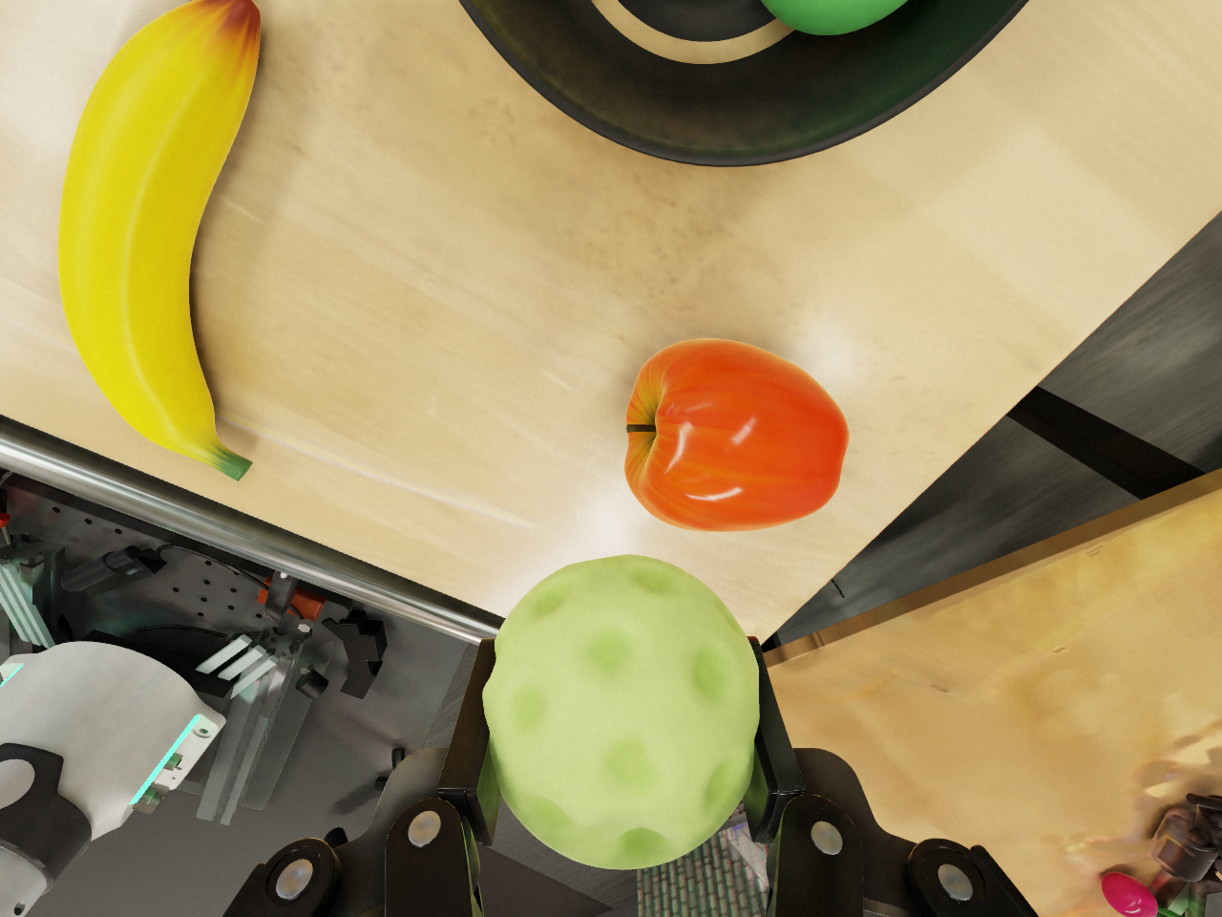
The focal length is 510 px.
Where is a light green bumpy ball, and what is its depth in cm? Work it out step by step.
Pixel: (619, 651)
Edges: (485, 714), (758, 709)
Apparent size = sqrt((758 - 485)**2 + (714 - 709)**2) = 273 px
Actual size ~ 5.5 cm
Depth = focal length * actual size / apparent size = 510 * 5.5 / 273 = 10.3 cm
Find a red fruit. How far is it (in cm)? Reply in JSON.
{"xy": [695, 413], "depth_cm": 17.0}
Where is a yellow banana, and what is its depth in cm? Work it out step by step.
Pixel: (138, 177)
Edges: (153, 442), (161, 15)
Apparent size = sqrt((161 - 153)**2 + (442 - 15)**2) = 427 px
Actual size ~ 15.3 cm
Depth = focal length * actual size / apparent size = 510 * 15.3 / 427 = 18.3 cm
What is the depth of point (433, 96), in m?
0.184
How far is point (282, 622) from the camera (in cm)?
51.6
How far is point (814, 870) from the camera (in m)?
0.082
